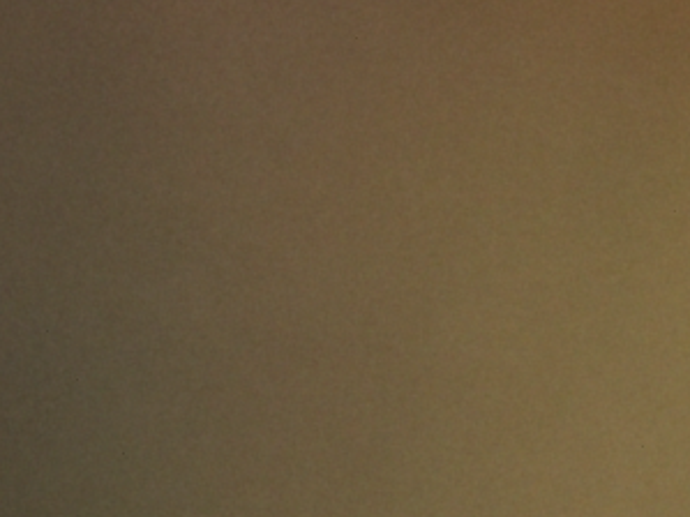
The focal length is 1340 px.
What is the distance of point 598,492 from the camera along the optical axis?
34.0 cm

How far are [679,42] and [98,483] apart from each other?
206 mm

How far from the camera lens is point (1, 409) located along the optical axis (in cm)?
32.1

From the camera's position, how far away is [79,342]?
32.9cm

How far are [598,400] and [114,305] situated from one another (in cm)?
12.7

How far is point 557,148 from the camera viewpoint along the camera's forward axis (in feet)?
1.21

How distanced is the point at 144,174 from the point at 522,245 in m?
0.10

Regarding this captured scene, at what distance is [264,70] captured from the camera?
0.36 meters

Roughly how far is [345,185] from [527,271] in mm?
54

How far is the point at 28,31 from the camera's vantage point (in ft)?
1.16

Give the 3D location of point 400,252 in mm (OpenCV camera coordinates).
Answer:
(15, -1, 352)

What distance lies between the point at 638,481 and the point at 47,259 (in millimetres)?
160

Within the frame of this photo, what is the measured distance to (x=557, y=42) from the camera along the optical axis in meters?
0.38

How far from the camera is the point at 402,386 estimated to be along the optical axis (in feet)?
1.11

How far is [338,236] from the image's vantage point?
350 millimetres

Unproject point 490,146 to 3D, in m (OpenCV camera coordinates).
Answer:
(0.040, -0.030, 0.366)

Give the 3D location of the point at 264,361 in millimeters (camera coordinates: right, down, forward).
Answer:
(-20, 26, 336)

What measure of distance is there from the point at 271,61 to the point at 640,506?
0.15 meters
